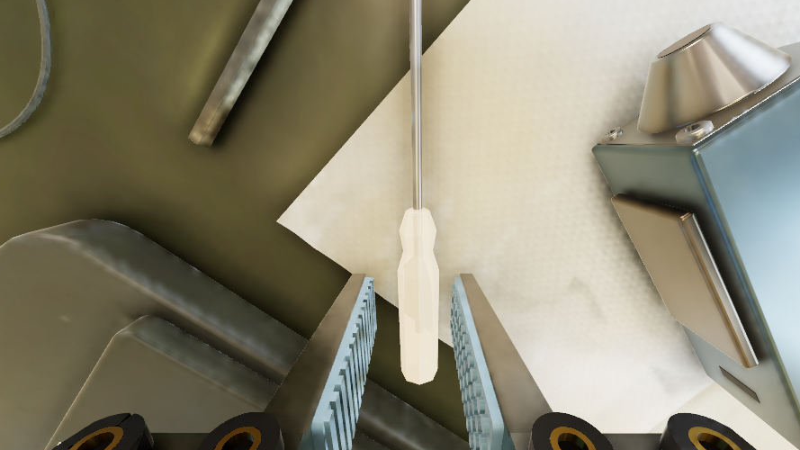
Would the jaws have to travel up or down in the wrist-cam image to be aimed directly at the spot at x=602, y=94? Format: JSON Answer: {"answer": "up"}
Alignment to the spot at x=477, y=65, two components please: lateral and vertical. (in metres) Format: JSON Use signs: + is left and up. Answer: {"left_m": -0.021, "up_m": 0.079}
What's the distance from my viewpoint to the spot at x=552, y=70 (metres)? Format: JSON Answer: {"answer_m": 0.097}
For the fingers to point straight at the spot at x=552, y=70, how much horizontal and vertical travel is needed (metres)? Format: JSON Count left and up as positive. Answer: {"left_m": -0.045, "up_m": 0.078}
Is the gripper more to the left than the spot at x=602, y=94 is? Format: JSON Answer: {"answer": true}
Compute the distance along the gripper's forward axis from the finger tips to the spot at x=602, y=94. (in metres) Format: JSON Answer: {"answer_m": 0.017}
